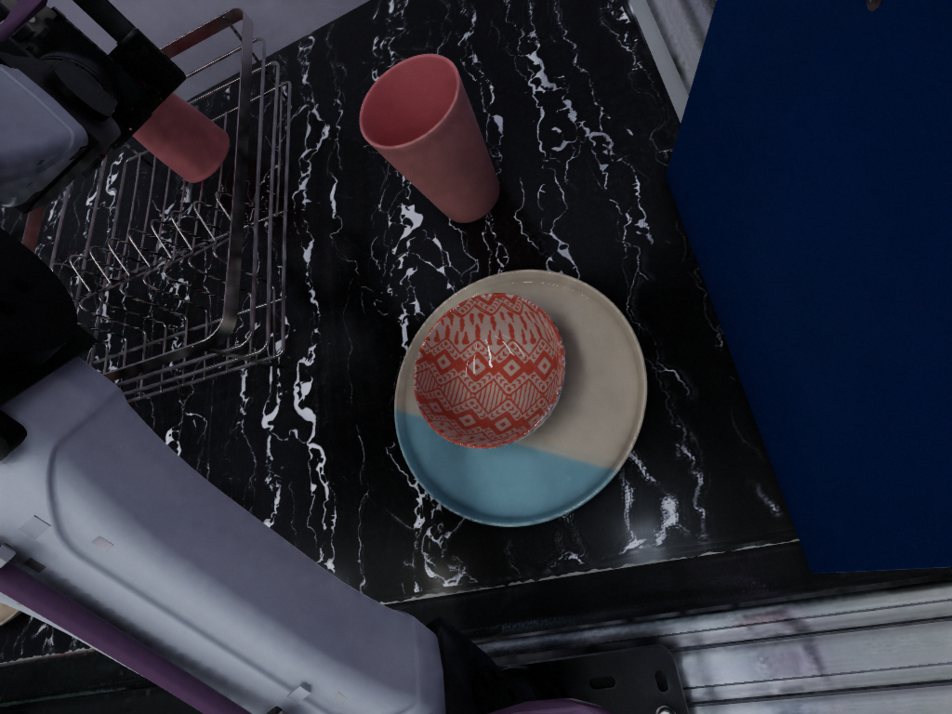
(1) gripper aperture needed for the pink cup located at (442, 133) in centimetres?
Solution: 8.0 cm
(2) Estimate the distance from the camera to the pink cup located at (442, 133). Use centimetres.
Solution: 39.9 cm
